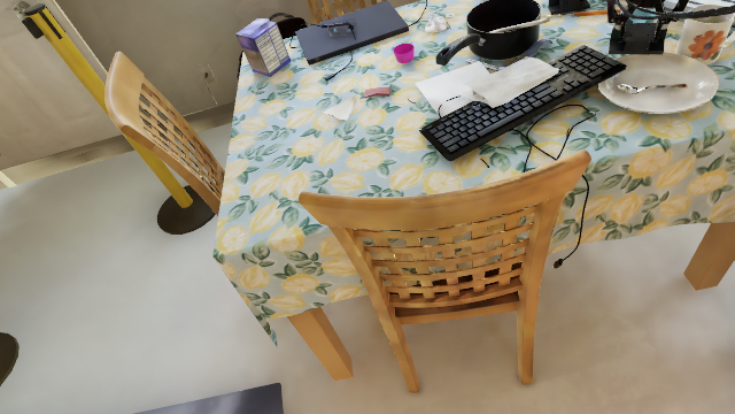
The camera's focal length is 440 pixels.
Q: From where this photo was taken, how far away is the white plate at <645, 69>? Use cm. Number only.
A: 99
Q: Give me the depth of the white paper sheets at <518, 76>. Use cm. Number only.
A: 102
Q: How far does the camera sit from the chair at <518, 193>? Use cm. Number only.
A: 63
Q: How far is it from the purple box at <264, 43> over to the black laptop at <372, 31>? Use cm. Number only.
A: 33
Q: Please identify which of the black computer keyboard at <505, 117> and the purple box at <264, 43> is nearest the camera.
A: black computer keyboard
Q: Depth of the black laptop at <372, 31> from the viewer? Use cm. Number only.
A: 138
